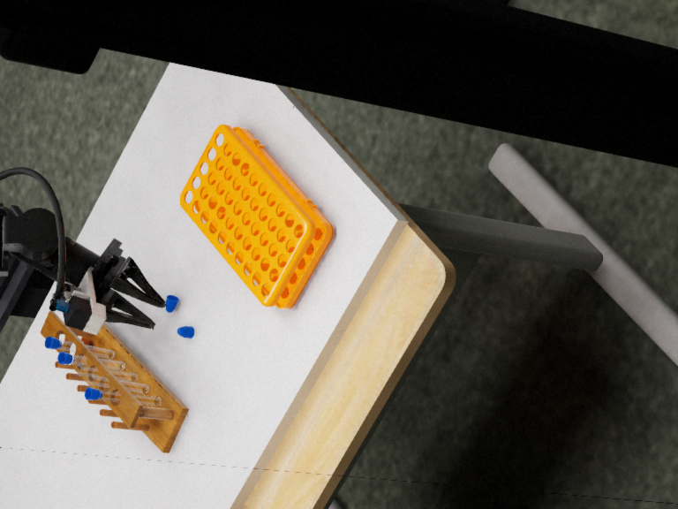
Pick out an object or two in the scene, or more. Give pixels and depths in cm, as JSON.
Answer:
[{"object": "orange plastic test tube rack", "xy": [266, 228], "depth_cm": 323.2}]

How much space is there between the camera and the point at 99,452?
11.472ft

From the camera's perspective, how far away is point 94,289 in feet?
10.925

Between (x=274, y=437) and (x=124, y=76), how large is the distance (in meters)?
1.395

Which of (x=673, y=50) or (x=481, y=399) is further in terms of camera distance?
(x=481, y=399)

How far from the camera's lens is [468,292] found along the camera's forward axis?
3850mm

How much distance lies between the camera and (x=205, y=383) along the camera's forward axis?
3353 millimetres

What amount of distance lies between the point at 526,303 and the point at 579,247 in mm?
187

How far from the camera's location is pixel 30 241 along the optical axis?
3.259 meters

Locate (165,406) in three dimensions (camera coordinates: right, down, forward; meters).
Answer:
(-0.225, 0.196, 3.386)

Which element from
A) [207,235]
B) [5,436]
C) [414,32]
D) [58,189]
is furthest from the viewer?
[58,189]

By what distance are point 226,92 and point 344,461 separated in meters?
0.526

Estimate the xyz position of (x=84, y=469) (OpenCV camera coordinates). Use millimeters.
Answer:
(-343, 289, 3516)

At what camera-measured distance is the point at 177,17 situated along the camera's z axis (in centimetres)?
170.1

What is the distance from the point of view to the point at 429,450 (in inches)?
152.45

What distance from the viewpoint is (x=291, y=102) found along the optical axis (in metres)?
3.290

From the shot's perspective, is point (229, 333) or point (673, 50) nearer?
point (673, 50)

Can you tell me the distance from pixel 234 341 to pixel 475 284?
2.040 ft
